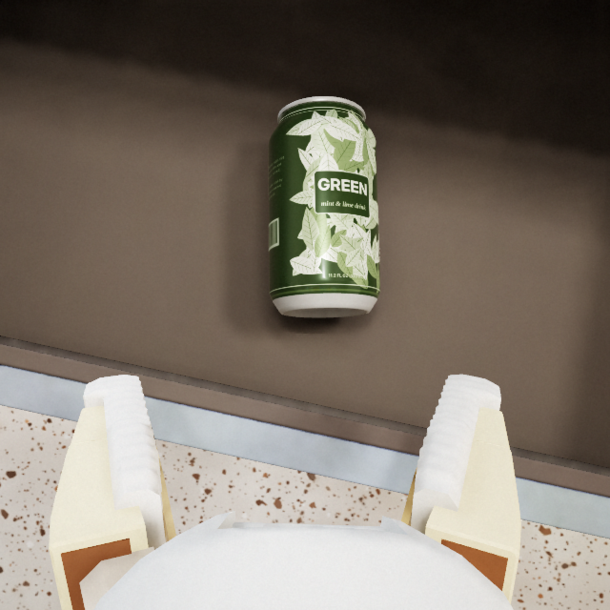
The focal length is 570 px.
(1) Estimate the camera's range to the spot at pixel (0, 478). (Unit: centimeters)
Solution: 98.1 centimeters
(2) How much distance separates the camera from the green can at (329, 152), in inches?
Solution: 12.4 inches
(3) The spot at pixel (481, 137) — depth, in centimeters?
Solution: 38.7 centimeters
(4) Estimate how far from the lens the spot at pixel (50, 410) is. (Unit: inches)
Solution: 10.4 inches
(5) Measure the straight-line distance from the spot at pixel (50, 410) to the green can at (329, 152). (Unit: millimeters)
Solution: 194 millimeters
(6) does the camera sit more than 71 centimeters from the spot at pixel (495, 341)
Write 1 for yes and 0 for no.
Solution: 0
